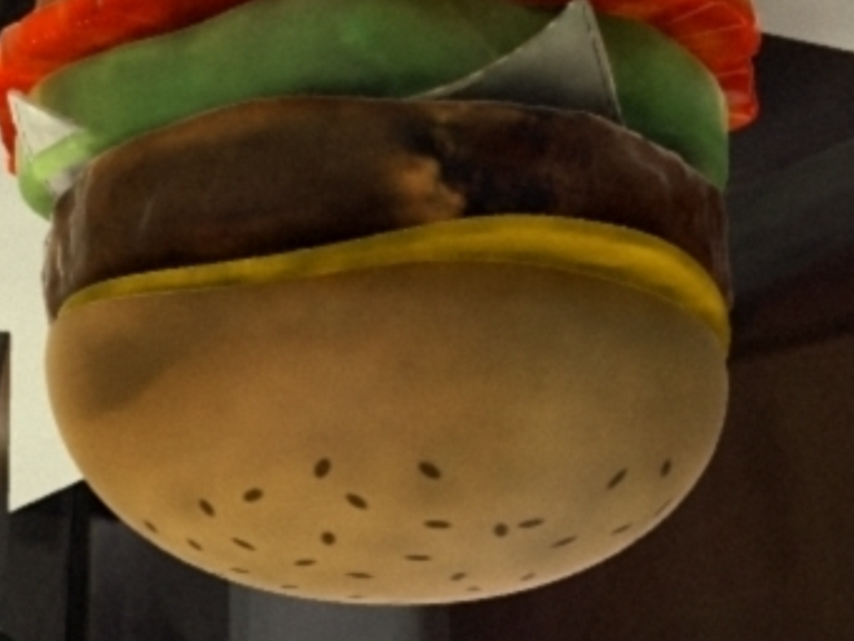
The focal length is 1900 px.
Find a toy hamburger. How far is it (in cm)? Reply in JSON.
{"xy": [531, 76], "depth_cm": 16.0}
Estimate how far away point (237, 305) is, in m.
0.16
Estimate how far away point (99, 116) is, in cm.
17.5
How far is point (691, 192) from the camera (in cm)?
16.7
